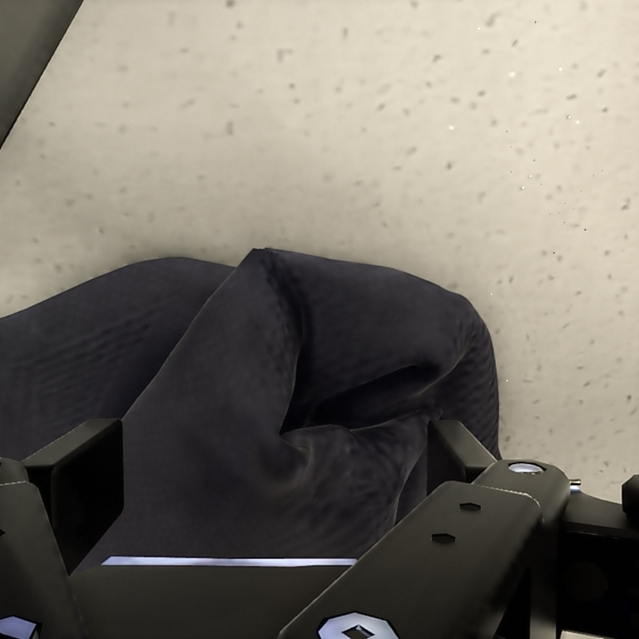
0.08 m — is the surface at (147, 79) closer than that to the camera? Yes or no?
no
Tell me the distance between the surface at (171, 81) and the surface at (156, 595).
0.177 m
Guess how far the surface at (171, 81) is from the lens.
0.199 m
